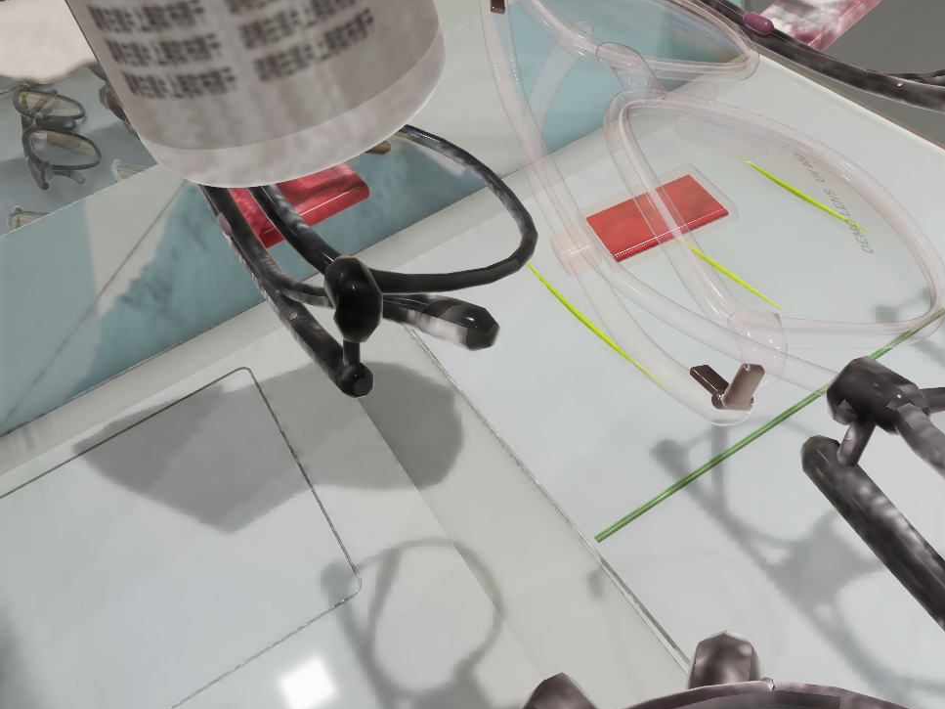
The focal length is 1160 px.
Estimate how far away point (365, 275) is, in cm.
17.5
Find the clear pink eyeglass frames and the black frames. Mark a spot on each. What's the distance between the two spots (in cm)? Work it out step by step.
Clear pink eyeglass frames: pixel (807, 233), depth: about 17.3 cm
Black frames: pixel (392, 223), depth: about 19.4 cm
Offset across the image: about 6.6 cm
Depth offset = 19.4 - 17.3 = 2.1 cm
Straight-line distance = sqrt(offset across the image^2 + depth offset^2) = sqrt(6.6^2 + 2.1^2) = 6.9 cm
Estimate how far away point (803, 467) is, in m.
0.141
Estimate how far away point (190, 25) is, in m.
0.100
